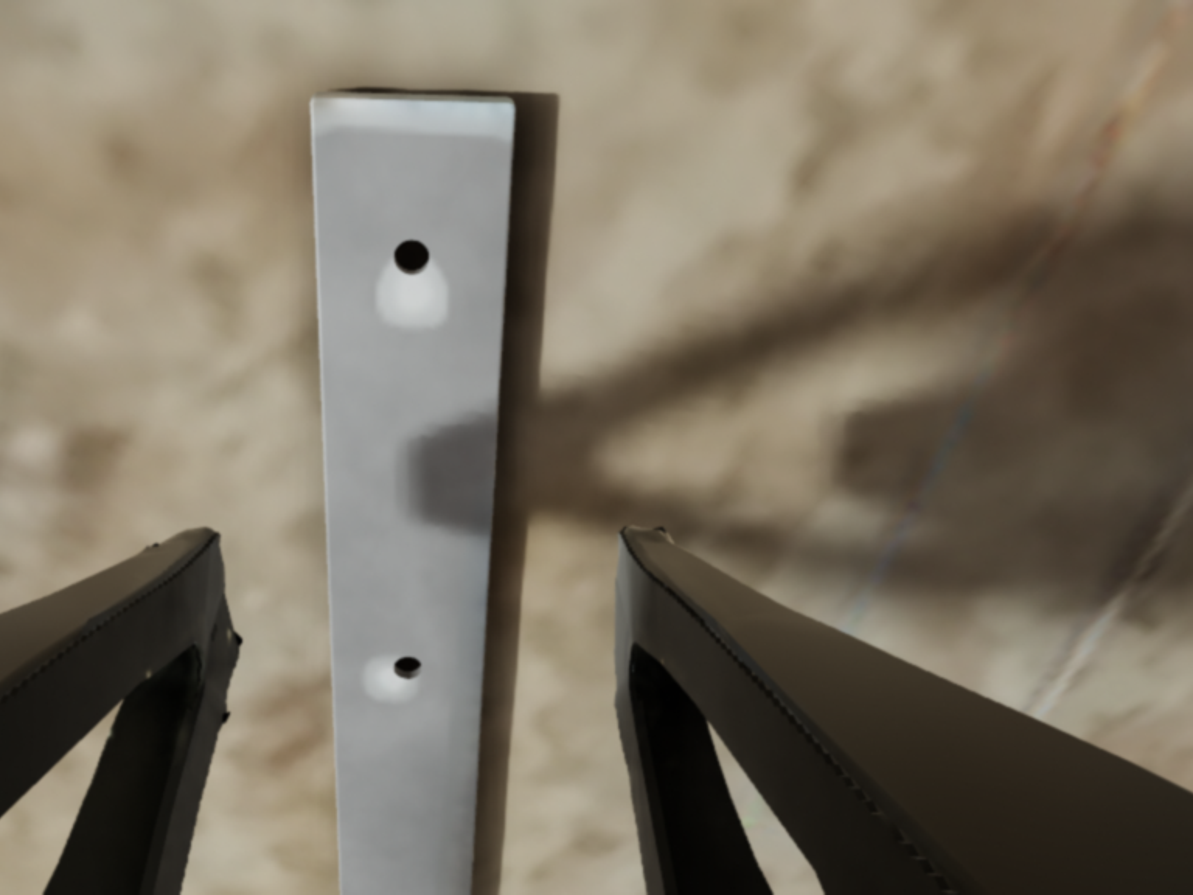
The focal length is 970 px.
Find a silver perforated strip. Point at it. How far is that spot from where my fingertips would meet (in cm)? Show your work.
Where the fingertips would meet: pixel (421, 577), depth ≈ 11.0 cm
Silver perforated strip: pixel (432, 496), depth ≈ 12.9 cm
Forward = object depth - fingertip depth = 12.9 - 11.0 = 1.9 cm
Right of the fingertips ≈ 0.1 cm
Down from the fingertips ≈ -0.8 cm
Total distance = √(forward² + right² + down²) = √(1.9² + 0.1² + (-0.8)²) = 2.1 cm
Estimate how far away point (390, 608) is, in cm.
13.7
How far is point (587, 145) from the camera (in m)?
0.113
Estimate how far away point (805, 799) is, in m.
0.055
